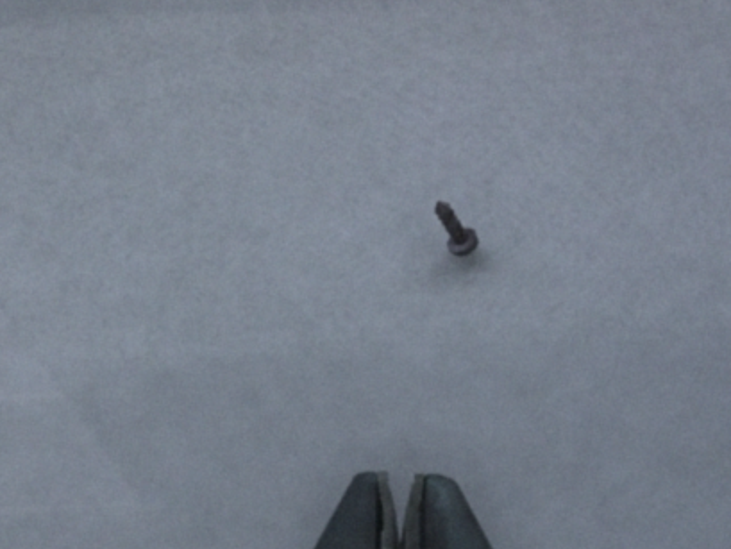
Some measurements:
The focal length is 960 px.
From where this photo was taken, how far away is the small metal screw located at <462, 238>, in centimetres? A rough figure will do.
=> 13 centimetres
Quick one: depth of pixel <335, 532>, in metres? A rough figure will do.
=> 0.08 metres
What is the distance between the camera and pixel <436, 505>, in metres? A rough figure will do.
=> 0.09 metres
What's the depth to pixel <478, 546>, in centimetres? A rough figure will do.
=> 8 centimetres
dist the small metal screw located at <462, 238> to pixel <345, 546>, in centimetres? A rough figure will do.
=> 6 centimetres
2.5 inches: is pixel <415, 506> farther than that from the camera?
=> Yes
